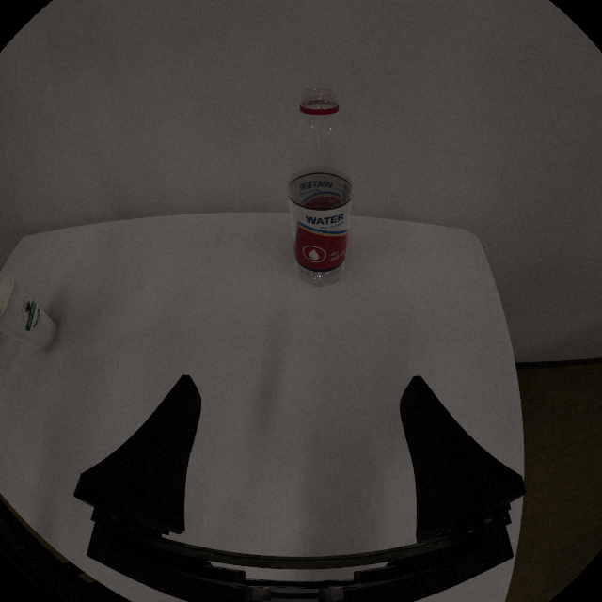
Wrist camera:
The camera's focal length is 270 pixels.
Who's farther from the camera here, the surface at (397, 310) or the clear water bottle at (324, 225)?

Looks like the surface at (397, 310).

Measured from the camera, is the surface at (294, 38) farther than the white paper cup at (28, 323)?

no

what is distance of the surface at (155, 433) to the camera
[cm]

Somewhere near 8.1 cm.

Please compare the surface at (190, 103) and the surface at (227, 210) and say which is nearer to the camera.

The surface at (190, 103), I think.

Is the surface at (473, 405) more remote from the camera than the surface at (413, 446)?

yes

Estimate, in the real 3D scene, the distance from the clear water bottle at (324, 225) to the white paper cup at (28, 323). [cm]

44.3 cm or so.

